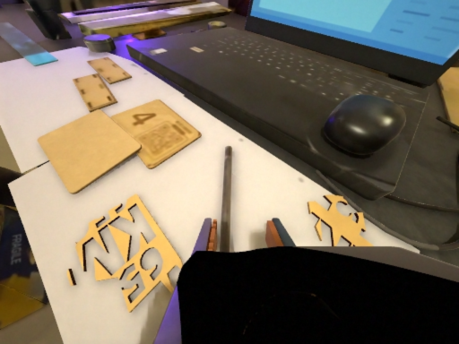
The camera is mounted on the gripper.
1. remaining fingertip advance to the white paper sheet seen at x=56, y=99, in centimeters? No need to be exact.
About 15 centimeters.
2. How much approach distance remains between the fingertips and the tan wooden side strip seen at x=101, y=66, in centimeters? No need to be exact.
About 23 centimeters.
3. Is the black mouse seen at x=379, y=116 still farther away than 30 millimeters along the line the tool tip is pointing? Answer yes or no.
Yes.
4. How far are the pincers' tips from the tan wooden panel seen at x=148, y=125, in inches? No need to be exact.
About 7 inches.
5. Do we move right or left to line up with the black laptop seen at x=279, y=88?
Right.
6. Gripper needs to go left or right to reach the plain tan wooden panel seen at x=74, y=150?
Left.
